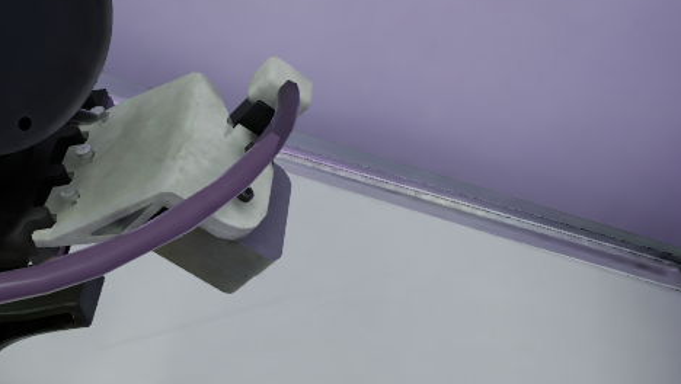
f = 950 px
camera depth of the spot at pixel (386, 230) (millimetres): 762
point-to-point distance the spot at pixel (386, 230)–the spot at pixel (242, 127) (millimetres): 468
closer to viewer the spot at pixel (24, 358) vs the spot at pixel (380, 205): spot at pixel (24, 358)
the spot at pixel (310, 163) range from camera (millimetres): 824
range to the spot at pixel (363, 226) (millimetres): 759
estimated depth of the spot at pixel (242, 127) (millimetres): 301
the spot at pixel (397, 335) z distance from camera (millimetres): 686
